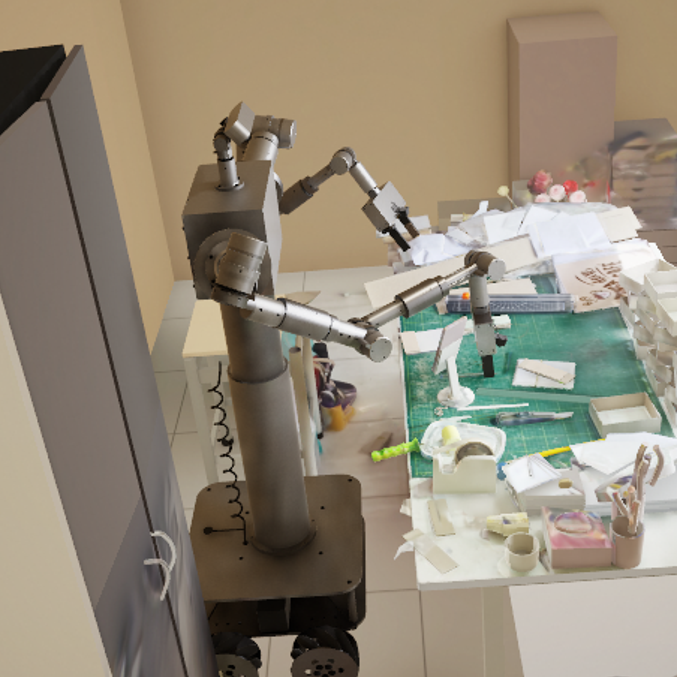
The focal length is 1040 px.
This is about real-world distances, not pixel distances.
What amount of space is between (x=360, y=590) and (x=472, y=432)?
0.755m

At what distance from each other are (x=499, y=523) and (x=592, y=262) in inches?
43.93

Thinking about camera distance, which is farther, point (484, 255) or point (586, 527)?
point (484, 255)

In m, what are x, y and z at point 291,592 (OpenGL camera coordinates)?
(-0.123, -0.664, -2.746)

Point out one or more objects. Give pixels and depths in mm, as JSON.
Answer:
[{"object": "tape dispenser", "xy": [472, 454], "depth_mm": 2207}, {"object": "paper trimmer", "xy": [515, 303], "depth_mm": 2865}]

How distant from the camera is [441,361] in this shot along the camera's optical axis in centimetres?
247.2

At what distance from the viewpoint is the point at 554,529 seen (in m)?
2.031

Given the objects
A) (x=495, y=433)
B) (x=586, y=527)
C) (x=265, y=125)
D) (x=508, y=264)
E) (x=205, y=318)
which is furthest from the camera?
(x=205, y=318)

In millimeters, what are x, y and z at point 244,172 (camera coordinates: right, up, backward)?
(-221, 391, -2462)

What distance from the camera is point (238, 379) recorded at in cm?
261.8

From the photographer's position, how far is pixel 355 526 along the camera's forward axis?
9.647 ft

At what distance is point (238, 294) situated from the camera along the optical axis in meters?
2.046

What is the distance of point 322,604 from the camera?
9.472 ft

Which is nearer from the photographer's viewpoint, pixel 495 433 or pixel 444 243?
pixel 495 433

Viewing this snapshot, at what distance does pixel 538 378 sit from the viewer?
8.382ft

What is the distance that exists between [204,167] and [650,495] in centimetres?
127.3

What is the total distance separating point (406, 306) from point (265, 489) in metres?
0.727

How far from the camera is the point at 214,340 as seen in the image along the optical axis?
3298 millimetres
